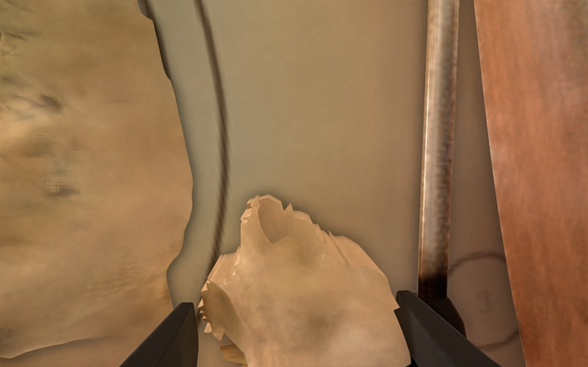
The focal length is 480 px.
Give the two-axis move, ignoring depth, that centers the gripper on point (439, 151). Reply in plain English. Aligning the claw with point (439, 151) in the tool frame takes 0.039 m to the right and 0.030 m up.
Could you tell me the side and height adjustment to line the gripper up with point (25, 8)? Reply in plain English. In the wrist camera view, aligning the jaws with point (25, 8) takes a move of 0.059 m to the left and 0.066 m up.
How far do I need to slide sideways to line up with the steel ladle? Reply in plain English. In the left-right direction, the steel ladle is displaced from the claw by 0.038 m to the right.
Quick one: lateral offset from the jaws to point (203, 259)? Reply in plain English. Seen from the wrist camera, point (203, 259) is offset from the fingertips by 0.026 m to the left.
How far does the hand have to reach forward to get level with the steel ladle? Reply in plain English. To be level with the steel ladle, the gripper must still advance 0.013 m.
